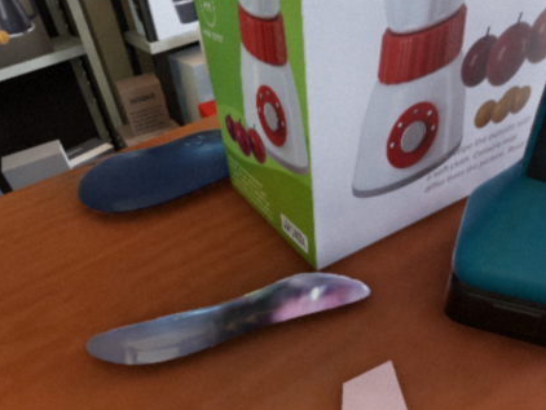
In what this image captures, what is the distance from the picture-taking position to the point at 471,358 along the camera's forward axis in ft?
0.820

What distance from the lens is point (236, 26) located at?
29.4 centimetres

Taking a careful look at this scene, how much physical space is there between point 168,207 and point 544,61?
34.3cm

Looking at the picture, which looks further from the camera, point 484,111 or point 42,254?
point 42,254

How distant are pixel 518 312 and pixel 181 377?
0.207m

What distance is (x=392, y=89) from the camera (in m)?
0.278

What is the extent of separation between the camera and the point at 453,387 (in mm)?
236

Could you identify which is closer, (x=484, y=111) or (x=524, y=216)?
(x=524, y=216)

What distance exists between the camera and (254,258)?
345 mm

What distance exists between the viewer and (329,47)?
23.8cm

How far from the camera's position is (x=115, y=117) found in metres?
1.752

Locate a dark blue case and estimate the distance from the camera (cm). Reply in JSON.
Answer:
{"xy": [150, 177], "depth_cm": 43.3}

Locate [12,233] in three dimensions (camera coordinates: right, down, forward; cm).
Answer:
(-28.1, 3.4, 41.4)

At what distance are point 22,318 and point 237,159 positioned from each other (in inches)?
9.11

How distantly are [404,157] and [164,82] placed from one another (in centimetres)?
136.9

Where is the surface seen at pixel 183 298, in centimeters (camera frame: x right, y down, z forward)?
(-7.4, 7.7, 31.3)

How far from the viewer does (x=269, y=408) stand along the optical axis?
23.2 cm

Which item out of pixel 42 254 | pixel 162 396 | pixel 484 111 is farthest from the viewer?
pixel 42 254
